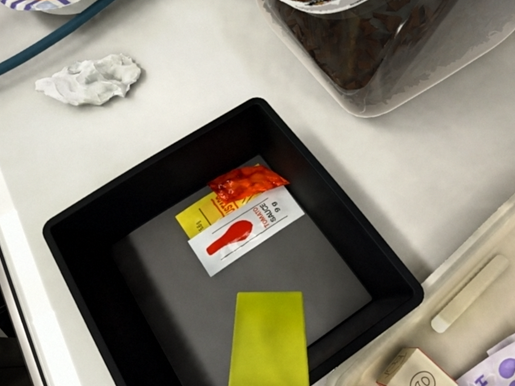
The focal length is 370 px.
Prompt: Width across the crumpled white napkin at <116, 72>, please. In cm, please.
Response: Close to 3.8 cm.

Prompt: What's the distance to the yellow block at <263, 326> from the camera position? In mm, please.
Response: Roughly 153 mm from the viewpoint.

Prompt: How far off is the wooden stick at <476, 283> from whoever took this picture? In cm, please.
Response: Maybe 25.5 cm.

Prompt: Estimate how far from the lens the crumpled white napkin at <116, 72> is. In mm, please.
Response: Maybe 327 mm.

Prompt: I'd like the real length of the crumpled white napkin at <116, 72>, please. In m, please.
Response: Roughly 0.085 m at its longest.

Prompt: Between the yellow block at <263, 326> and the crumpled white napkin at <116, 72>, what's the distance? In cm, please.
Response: It's about 28.0 cm.

